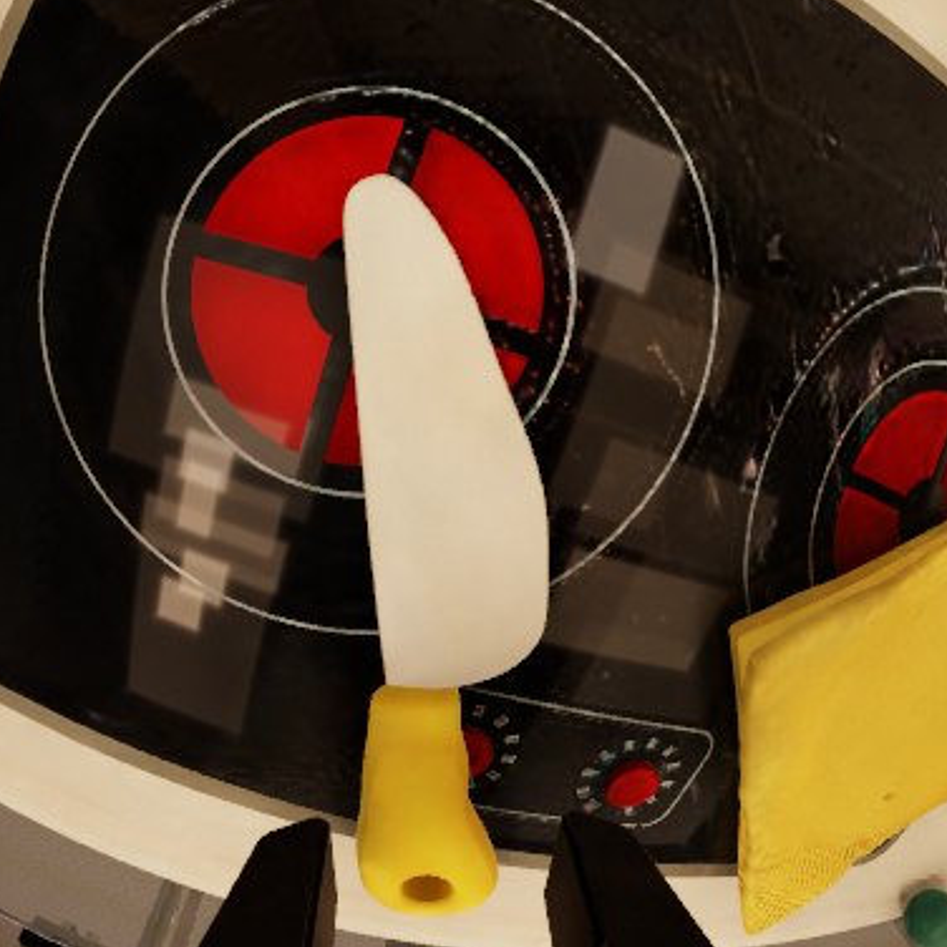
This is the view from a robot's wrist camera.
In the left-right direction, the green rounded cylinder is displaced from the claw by 7.3in to the right.
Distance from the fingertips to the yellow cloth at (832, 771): 3.4in.
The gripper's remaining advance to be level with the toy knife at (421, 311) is 0.4in.
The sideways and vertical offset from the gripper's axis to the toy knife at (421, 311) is 0.2in to the left and 3.5in up.
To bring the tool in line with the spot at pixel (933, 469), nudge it right.
